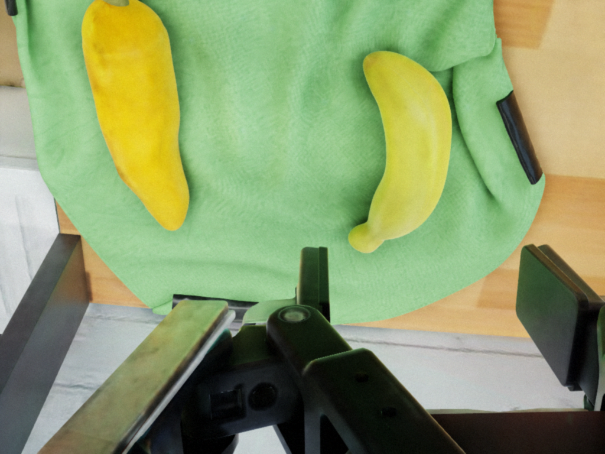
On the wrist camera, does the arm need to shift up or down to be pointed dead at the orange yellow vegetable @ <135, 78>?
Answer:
Up
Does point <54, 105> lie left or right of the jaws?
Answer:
Left
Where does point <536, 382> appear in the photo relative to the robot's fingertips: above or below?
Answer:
Below
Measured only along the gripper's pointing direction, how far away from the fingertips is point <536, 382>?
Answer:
Approximately 0.131 meters
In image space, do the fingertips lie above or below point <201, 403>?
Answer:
Above
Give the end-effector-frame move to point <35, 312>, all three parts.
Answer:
0.157 meters to the left / 0.064 meters down / 0.090 meters forward
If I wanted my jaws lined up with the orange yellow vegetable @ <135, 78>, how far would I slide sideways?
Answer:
0.099 meters to the left
